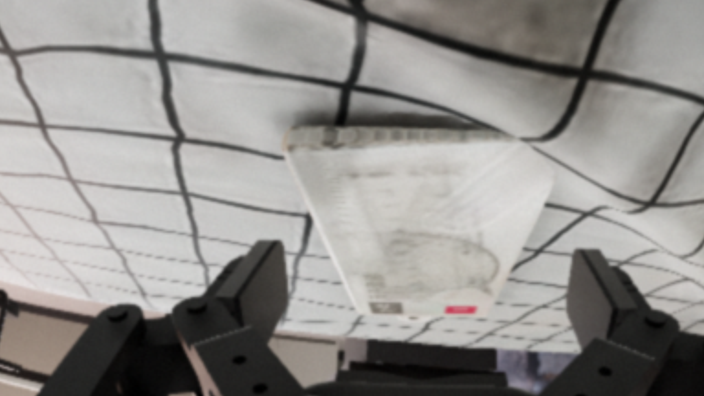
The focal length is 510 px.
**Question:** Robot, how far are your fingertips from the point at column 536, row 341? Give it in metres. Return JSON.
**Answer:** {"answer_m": 0.250}

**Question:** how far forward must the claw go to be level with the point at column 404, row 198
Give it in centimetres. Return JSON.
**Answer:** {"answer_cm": 1.1}

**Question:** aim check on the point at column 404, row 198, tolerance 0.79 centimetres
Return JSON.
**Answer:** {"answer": false}

